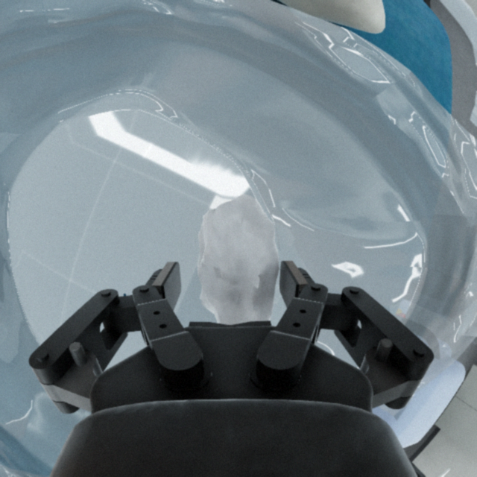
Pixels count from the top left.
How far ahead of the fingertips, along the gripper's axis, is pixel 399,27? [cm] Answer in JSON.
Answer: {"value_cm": 10}
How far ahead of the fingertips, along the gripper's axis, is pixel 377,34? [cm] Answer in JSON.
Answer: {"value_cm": 8}
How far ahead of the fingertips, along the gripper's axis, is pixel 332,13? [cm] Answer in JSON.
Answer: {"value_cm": 1}
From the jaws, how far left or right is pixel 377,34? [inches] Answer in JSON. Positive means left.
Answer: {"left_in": -7}
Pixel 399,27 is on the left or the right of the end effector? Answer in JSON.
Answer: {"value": "right"}
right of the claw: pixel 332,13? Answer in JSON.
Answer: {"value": true}
